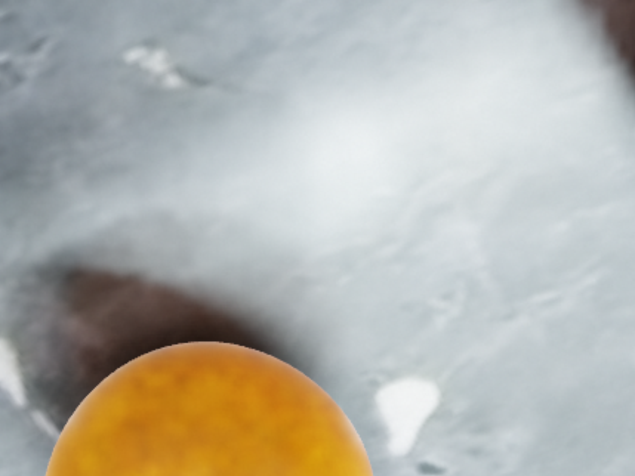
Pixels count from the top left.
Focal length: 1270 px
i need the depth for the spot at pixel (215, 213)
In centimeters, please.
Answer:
13.2 cm.
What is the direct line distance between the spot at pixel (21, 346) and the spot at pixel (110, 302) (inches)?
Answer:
0.5 in.
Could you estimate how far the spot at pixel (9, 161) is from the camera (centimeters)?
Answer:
12.6 cm.
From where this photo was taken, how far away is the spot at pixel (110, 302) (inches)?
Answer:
5.4 in.
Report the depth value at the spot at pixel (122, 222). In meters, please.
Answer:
0.131 m.
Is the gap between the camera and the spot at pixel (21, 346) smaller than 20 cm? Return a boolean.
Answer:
True
